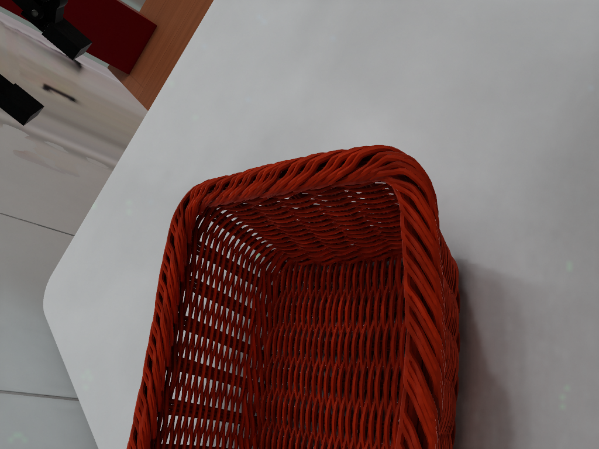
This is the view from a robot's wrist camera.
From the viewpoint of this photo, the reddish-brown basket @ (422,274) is 278 millimetres away.
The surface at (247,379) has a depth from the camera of 422 millimetres.
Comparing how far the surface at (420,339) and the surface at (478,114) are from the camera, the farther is the surface at (478,114).
